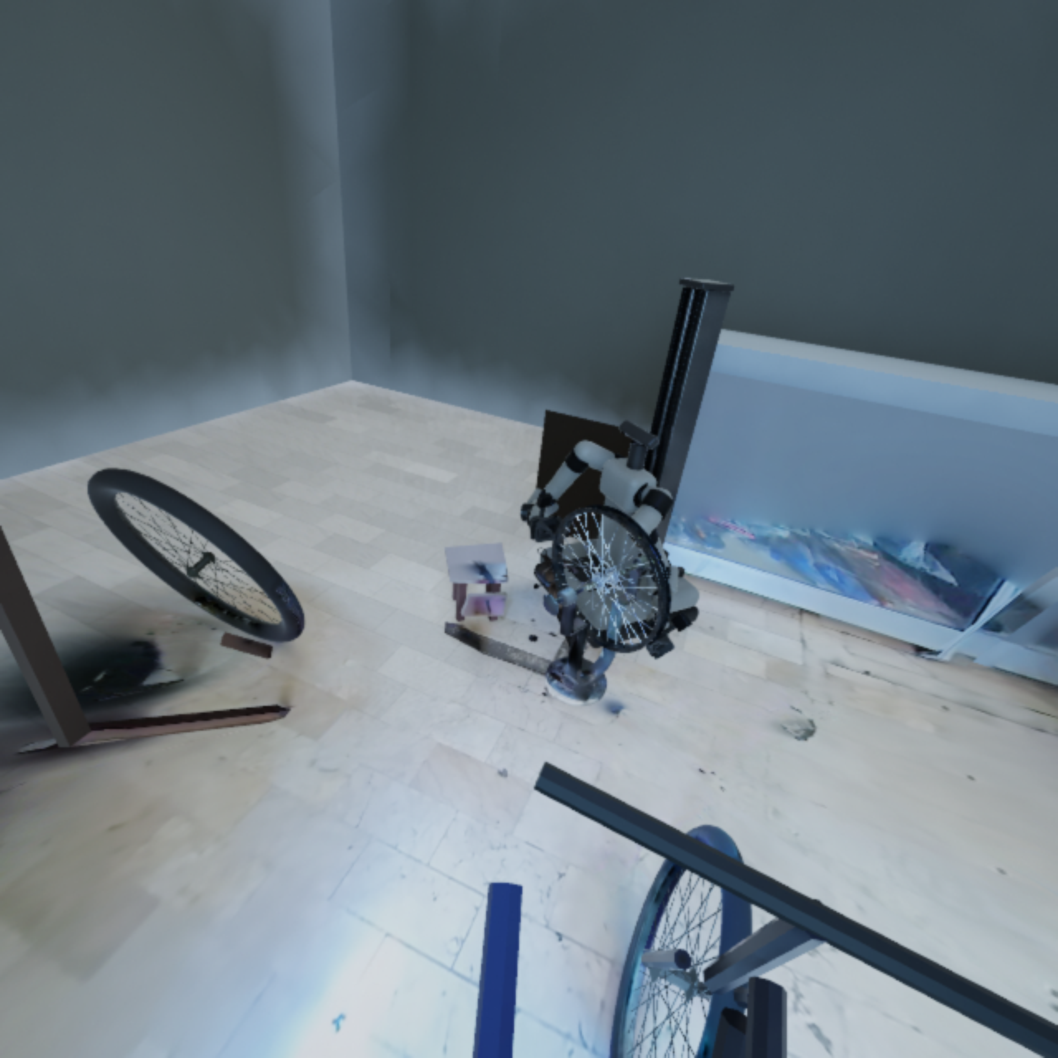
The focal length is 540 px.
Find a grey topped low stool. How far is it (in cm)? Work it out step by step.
Location: (486, 569)
Opposite edges: (473, 545), (483, 616)
Apparent size = √((483 − 473)² + (616 − 545)²) = 72 px
Real size ≈ 27.6 cm
Distance = focal length × real size / apparent size = 540 × 27.6 / 72 = 207.0 cm
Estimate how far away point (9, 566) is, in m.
1.11
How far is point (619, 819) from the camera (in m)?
0.47
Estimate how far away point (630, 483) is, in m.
1.79
